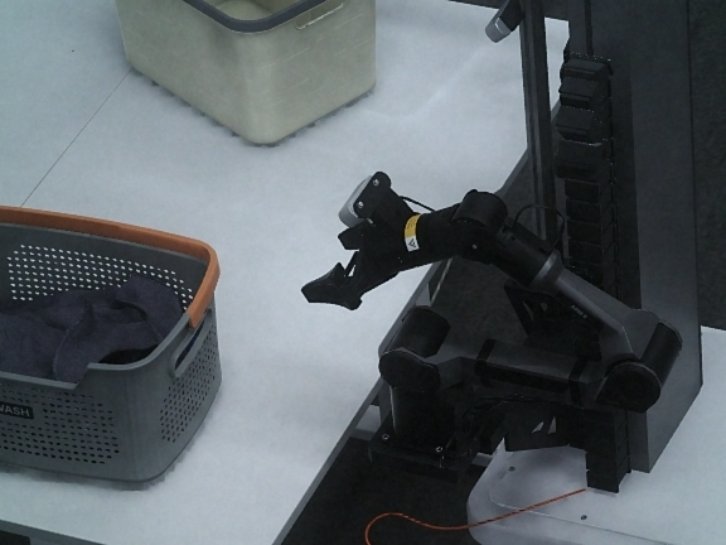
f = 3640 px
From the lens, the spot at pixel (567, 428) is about 4.60 meters away.
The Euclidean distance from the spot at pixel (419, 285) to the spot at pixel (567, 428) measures 0.27 meters.
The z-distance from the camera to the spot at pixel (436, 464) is 4.31 meters.
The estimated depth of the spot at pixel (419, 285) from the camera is 4.66 meters.
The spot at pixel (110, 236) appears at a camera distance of 4.49 meters.
